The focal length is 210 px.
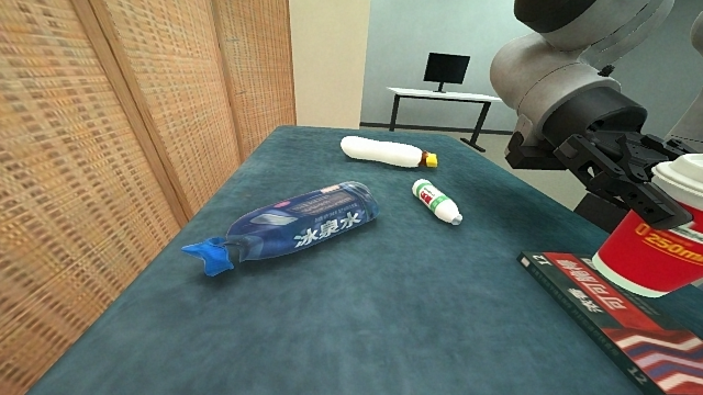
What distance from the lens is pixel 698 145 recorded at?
376 mm

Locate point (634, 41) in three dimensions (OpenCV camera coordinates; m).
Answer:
(0.346, -0.192, 0.255)

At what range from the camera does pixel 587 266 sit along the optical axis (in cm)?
28.2

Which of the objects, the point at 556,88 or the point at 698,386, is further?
the point at 556,88

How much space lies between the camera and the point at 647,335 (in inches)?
8.18

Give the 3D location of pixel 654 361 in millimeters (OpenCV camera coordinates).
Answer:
(272, 148, 188)

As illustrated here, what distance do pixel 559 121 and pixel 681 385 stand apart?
26.7 centimetres

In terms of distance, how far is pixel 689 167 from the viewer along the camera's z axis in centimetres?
16.8

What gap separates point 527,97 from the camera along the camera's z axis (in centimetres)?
29.6

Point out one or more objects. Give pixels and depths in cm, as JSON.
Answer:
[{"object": "white bottle", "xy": [411, 155], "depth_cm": 52.6}, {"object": "red cup", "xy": [649, 250], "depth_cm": 19.2}, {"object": "blue plastic bottle", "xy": [263, 237], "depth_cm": 24.1}]

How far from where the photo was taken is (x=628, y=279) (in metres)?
0.21

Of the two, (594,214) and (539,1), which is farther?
(594,214)

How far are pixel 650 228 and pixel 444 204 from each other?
204mm

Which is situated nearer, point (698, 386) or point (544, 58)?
point (698, 386)

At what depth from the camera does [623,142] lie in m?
0.21

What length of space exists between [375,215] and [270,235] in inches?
6.34

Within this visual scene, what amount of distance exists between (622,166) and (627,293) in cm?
16.7

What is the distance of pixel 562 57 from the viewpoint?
0.936 ft
